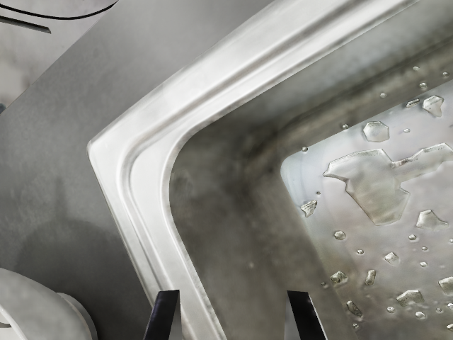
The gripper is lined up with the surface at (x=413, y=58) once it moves 126 millimeters right and 82 millimeters up.
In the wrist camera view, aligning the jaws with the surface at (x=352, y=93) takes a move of 92 millimeters right and 58 millimeters up.
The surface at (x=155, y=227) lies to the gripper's left.
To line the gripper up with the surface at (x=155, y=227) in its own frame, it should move 47 millimeters left and 21 millimeters down.
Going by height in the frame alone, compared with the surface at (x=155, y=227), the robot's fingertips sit lower.
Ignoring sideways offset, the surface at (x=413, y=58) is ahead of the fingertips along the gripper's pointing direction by 154 millimeters.
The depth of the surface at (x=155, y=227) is 218 millimeters.
